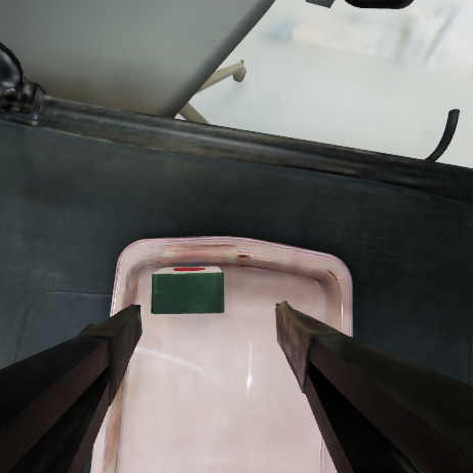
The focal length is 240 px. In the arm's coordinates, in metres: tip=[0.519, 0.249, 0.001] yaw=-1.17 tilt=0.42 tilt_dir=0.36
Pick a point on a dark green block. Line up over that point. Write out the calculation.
Dark green block: pixel (210, 300)
Spot straight below the gripper: (205, 306)
Error right in the image ≈ 0.002 m
Error up in the image ≈ 0.003 m
Image right, in the arm's axes = (cos(yaw), sin(yaw)) = (cos(-1.17), sin(-1.17)) = (0.390, -0.921)
Image up, in the arm's axes = (-sin(yaw), cos(yaw)) = (0.921, 0.390)
Move = error right × image right + error up × image up = 0.002 × (0.390, -0.921) + 0.003 × (0.921, 0.390) = (0.004, -0.001) m
Target = tip + move = (0.519, 0.249) + (0.004, -0.001) = (0.523, 0.248) m
Length of the move = √(0.004² + (-0.001)²) = 0.004 m
Already lined up (within 0.02 m)? 0.004 < 0.02, so yes
